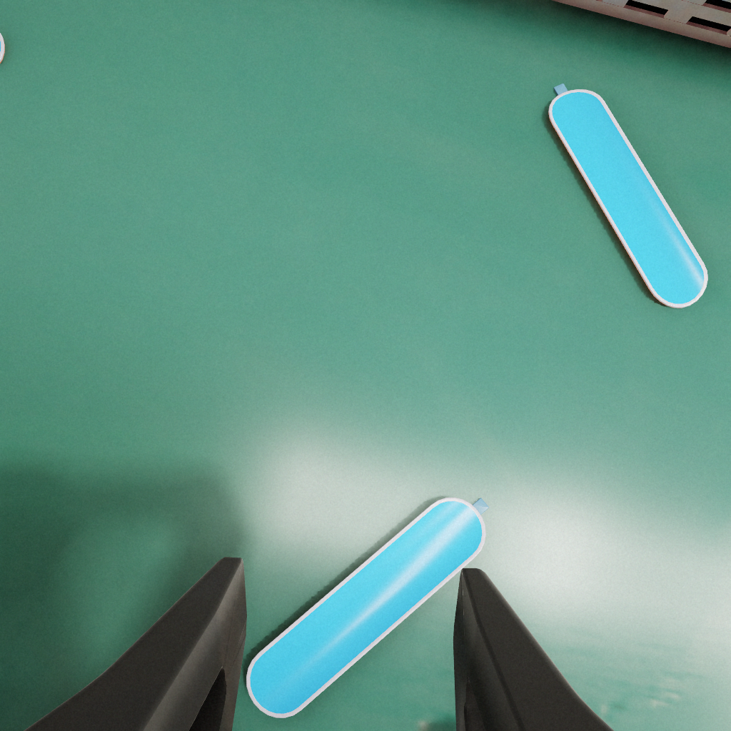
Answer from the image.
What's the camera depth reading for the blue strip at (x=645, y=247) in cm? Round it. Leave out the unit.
18
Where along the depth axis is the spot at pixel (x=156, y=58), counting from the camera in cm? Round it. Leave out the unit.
19
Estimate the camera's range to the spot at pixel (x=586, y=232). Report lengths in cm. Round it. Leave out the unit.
18
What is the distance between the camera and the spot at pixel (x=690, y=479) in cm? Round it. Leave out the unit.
16
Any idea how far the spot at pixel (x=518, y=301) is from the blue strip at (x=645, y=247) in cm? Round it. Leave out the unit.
3
